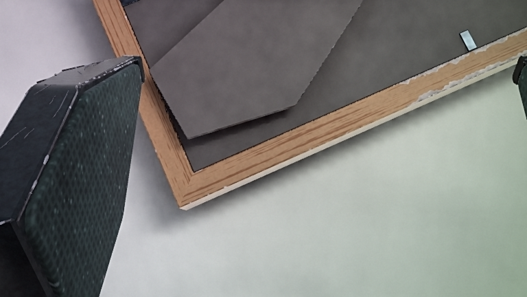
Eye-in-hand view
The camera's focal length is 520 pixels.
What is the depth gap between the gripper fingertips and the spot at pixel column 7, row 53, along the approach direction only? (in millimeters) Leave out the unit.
94

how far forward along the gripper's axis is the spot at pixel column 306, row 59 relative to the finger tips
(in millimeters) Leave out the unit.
69

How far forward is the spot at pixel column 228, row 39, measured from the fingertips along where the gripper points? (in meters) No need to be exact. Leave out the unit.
0.07

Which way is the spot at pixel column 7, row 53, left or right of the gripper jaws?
left

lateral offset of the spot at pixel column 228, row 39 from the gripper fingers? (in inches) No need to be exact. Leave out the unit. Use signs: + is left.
+1

